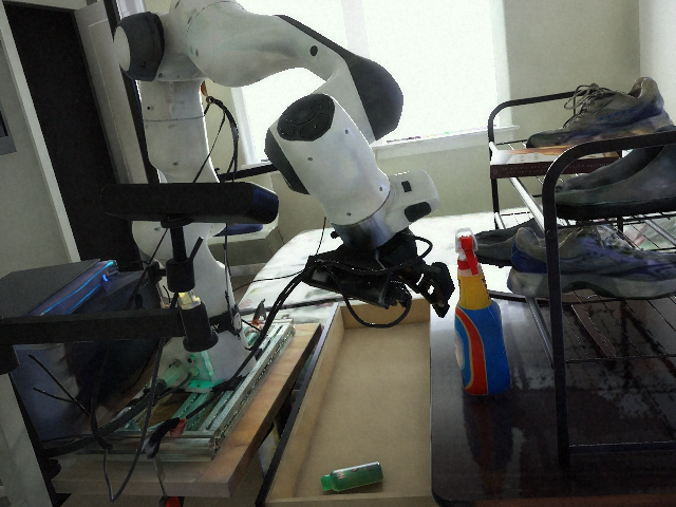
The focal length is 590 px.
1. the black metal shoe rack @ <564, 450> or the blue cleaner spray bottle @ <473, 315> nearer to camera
the black metal shoe rack
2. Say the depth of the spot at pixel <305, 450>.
41.9 in
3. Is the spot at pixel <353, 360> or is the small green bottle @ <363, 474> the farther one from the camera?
the spot at pixel <353, 360>
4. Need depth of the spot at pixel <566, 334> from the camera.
43.1 in
